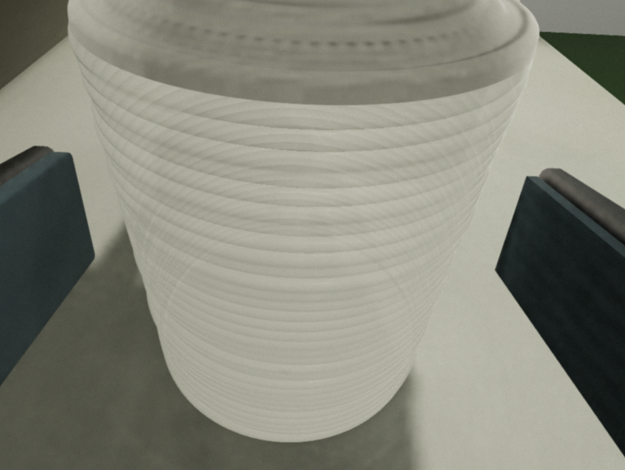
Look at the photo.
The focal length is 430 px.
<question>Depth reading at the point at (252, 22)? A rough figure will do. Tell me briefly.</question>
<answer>About 7 cm.</answer>
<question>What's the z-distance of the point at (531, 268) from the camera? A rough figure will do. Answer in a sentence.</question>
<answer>I'd estimate 7 cm.</answer>
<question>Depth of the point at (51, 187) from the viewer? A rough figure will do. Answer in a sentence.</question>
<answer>The depth is 7 cm.</answer>
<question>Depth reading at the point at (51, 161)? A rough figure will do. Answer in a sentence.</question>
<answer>It's 7 cm away.</answer>
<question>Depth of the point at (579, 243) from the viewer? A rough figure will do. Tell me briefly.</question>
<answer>6 cm or so.</answer>
